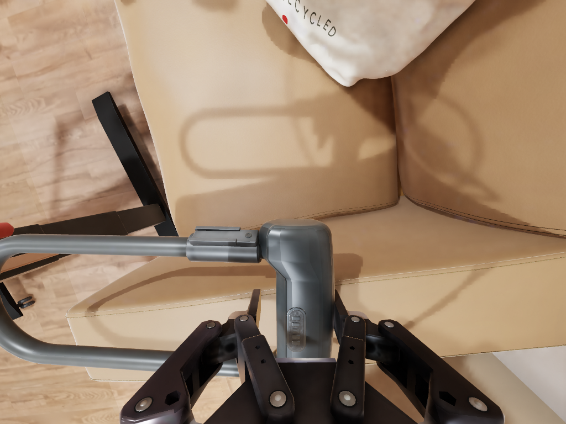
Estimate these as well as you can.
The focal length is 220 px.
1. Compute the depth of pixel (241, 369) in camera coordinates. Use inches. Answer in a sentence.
From the viewpoint of this photo, pixel (241, 369) is 4.5 inches away.
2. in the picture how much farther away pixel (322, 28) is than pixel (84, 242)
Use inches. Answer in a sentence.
The distance from the camera to pixel (322, 28) exceeds that to pixel (84, 242) by 6.8 inches.
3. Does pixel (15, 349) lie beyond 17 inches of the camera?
Nope
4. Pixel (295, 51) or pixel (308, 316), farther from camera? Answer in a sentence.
Looking at pixel (295, 51) and pixel (308, 316), the one further back is pixel (295, 51).
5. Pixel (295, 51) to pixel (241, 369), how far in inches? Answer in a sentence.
In the real scene, pixel (295, 51) and pixel (241, 369) are separated by 18.1 inches, point to point.
